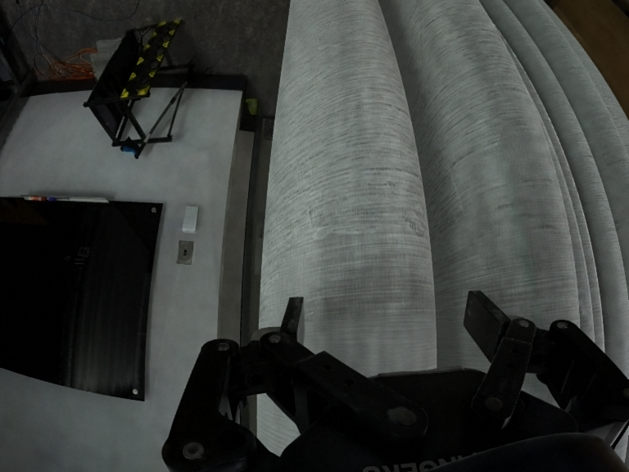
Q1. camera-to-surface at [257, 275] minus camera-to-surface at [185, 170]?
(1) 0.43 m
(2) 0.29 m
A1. (2)

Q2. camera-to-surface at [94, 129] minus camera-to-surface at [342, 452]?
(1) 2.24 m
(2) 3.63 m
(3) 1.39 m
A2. (3)

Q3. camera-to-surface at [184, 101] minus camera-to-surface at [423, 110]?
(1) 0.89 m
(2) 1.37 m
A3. (2)

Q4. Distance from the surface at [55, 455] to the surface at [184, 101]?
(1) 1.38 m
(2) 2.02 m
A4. (2)

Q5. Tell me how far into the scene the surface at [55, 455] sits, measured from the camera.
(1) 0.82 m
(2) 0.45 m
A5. (1)

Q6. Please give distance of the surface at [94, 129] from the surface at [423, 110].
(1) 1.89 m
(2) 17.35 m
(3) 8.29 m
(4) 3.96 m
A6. (1)

